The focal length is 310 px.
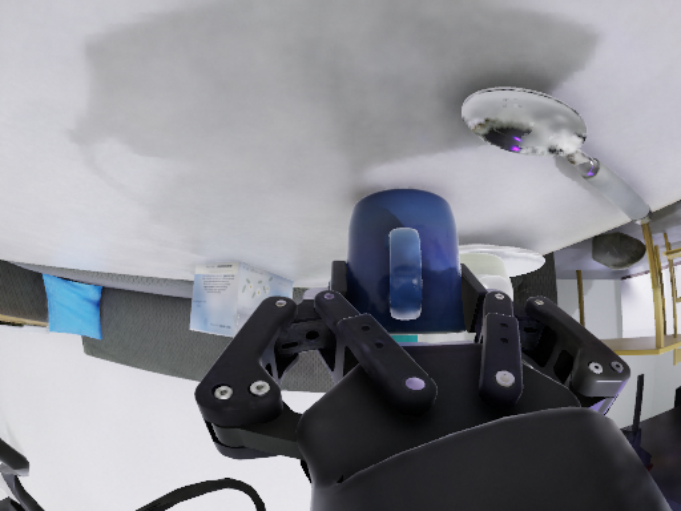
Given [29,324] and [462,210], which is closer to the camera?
[462,210]

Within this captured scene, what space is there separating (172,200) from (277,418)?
0.142 meters

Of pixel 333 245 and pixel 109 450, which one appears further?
pixel 109 450

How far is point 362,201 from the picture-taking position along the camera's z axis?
0.151 m

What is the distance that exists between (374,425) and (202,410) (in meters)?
0.044

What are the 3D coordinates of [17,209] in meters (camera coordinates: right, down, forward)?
(-0.270, -0.038, 0.159)

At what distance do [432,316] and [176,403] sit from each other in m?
1.493

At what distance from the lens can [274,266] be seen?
34.9cm

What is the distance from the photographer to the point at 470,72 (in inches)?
2.78

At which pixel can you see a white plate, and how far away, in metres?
(527, 261), 0.241 metres

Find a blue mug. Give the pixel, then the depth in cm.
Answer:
(383,272), 13.1 cm

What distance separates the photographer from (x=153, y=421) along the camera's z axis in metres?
1.161

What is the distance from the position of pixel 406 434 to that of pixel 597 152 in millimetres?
128

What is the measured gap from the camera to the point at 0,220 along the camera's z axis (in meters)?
0.180

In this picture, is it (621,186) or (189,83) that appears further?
(621,186)

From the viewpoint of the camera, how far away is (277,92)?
0.084m

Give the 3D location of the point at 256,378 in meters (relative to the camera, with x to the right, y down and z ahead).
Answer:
(-0.023, 0.033, 0.078)

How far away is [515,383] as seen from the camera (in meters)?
0.069

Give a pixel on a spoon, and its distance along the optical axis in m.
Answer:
(557, 131), 0.083 m

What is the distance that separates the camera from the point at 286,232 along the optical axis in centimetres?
22.1
